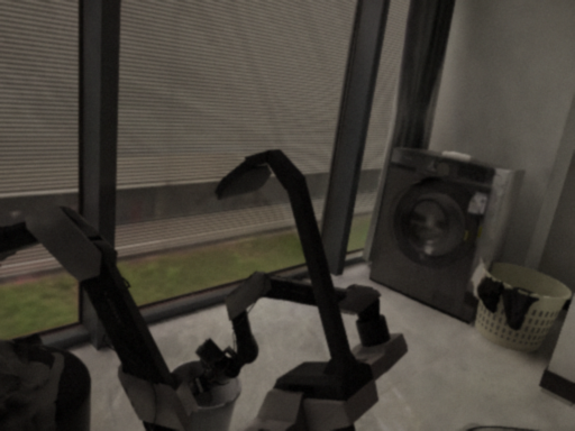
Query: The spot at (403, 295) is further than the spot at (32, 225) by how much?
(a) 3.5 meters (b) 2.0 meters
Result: b
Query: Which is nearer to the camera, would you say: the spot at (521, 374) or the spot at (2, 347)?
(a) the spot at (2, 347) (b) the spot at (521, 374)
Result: a
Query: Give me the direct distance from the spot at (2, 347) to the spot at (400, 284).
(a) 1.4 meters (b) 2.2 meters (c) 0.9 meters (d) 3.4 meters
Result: b
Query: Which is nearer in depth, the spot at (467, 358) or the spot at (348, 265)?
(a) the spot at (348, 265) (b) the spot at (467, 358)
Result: b
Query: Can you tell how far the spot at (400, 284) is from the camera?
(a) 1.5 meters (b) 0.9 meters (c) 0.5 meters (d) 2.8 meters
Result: d
